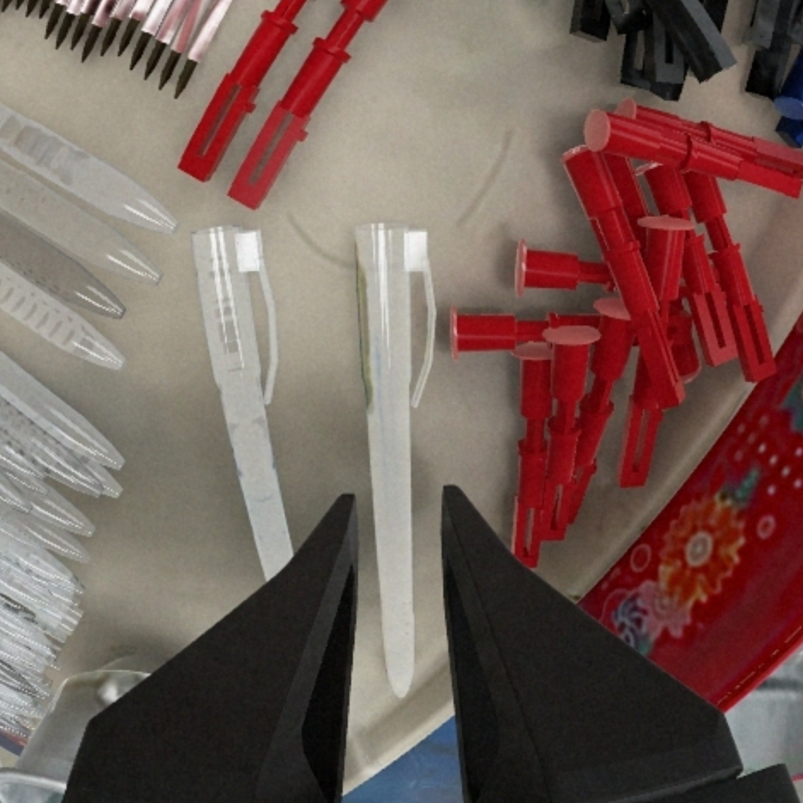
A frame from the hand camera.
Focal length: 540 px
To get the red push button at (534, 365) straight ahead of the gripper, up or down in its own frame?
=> up
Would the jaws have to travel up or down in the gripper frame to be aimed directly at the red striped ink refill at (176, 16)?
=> up
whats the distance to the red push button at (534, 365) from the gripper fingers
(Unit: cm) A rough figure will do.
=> 4 cm
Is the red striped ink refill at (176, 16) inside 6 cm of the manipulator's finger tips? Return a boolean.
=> false
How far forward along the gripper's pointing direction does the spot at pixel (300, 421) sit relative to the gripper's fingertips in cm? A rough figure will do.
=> 1 cm
